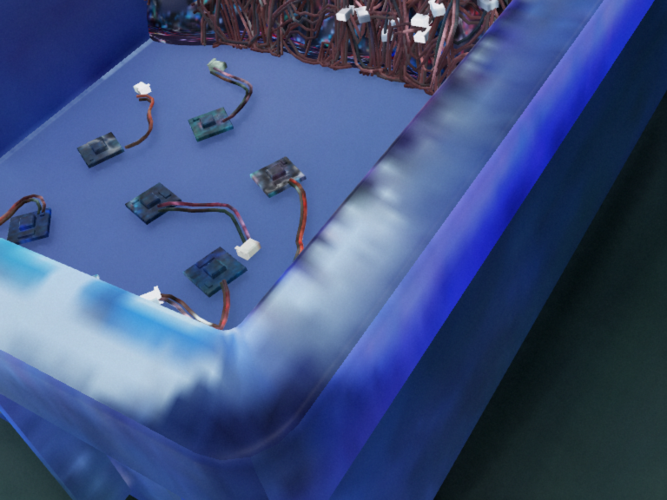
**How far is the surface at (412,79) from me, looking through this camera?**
~211mm

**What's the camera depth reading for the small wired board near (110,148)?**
~212mm

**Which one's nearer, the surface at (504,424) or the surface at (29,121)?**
The surface at (504,424)

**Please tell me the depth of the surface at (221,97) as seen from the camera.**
~225mm

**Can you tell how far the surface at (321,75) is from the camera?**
~224mm

